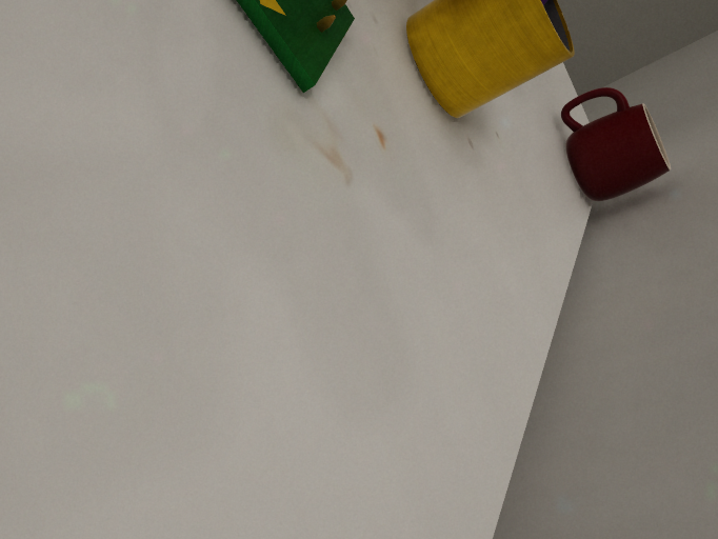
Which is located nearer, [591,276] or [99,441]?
[99,441]

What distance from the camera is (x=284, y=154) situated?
252mm

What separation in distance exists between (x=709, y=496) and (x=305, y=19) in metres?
0.265

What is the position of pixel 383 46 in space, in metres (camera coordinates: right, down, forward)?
(0.013, -0.131, 0.385)

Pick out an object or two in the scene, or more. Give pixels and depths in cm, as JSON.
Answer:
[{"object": "bedplate", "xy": [317, 15], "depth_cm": 30.2}, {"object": "red cup", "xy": [630, 160], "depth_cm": 70.5}, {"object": "pot", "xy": [485, 13], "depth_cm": 39.4}]

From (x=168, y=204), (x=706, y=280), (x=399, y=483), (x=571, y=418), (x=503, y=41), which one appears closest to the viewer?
(x=168, y=204)

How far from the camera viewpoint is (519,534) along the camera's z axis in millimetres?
291

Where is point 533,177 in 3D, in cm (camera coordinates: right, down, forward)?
(15.3, -8.0, 58.2)

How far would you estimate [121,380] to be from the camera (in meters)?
0.151

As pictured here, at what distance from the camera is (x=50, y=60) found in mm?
169

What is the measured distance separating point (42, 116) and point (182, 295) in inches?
2.37

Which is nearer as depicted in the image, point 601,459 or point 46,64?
point 46,64

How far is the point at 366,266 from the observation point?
275mm

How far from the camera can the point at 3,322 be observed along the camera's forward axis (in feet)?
0.429

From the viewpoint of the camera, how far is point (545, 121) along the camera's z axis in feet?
2.347

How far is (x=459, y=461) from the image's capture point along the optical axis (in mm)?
283

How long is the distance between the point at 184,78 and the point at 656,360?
1.031 feet

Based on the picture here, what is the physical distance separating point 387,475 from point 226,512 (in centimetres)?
8.4
